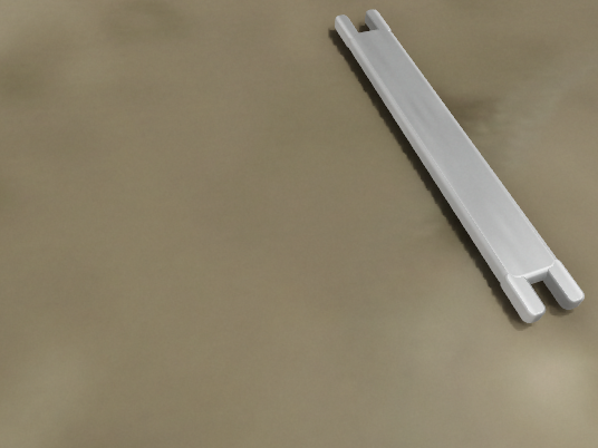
Q: i need the depth for the flat wrench at pixel (484, 195)
1. 91.1 cm 2. 23.2 cm 3. 46.0 cm 4. 11.7 cm
A: 4
Q: Please report the distance between the lens and the spot at (541, 260).
1. 10.7 cm 2. 2.3 cm 3. 1.0 cm 4. 4.9 cm
A: 1
Q: What is the Euclidean distance between the spot at (436, 143) and the flat wrench at pixel (484, 195)? Use cm.
A: 1.7 cm
Q: nearer the camera? the spot at (436, 143) or the spot at (534, 315)
1. the spot at (436, 143) 2. the spot at (534, 315)
A: 2
